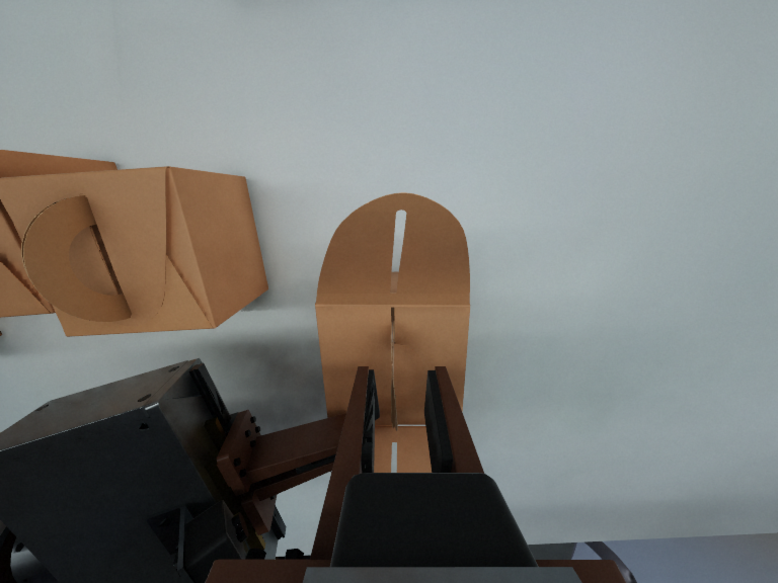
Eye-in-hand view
(1) Relative to my gripper, is the point at (39,207) on the left or the right?
Solution: left
(2) What left-right and up-down translation of the end effector aligns it with the point at (287,77), leaving depth alone, in centimetres?
Solution: 7.9 cm left, then 13.3 cm up
(3) Calculate the tool-frame translation, excluding approach, that aligns the gripper with the brown paper box located at (80,245). Measure in centimetres.
Solution: 17.5 cm left, then 4.2 cm up
(4) Gripper-to-point at (681,47) alignment offset, please. Measure in centimetres.
Solution: 20.0 cm right, then 15.0 cm up
(5) How much farther forward along the approach axis is the point at (287,77) than the fingertips, in centimetres?
Solution: ~16.9 cm
